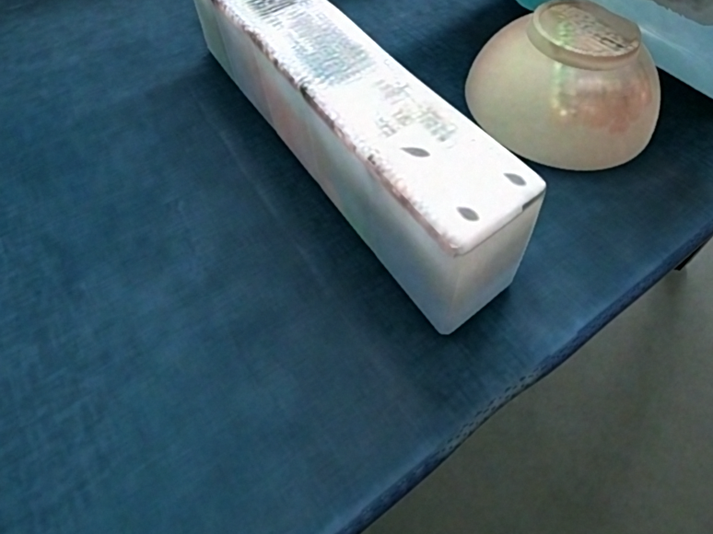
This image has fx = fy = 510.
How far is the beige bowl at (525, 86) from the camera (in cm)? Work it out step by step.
Actual span ≈ 10.7 cm
Opposite edges: (486, 43), (654, 127)
Span in pixels = √((654 - 486)² + (127 - 43)²) = 188 px
Distance = focal length × actual span / span in pixels = 510 × 10.7 / 188 = 29.0 cm
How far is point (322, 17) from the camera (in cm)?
26.4
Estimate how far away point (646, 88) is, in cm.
27.6
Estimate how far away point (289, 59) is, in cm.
24.2
